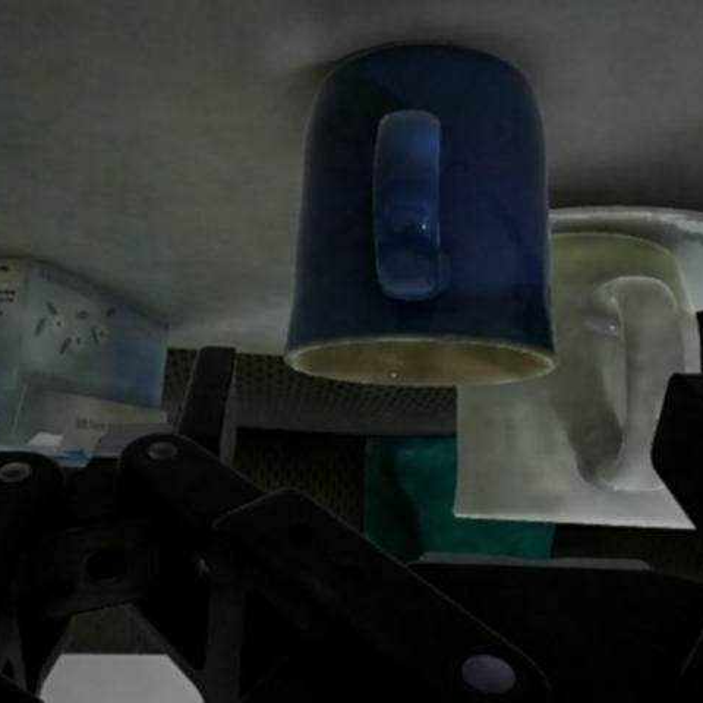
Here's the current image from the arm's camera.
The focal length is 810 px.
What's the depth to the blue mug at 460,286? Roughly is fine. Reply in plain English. Around 16 centimetres.
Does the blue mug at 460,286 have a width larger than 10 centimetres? no
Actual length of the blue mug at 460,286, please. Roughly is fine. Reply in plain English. It comes to about 9 centimetres.
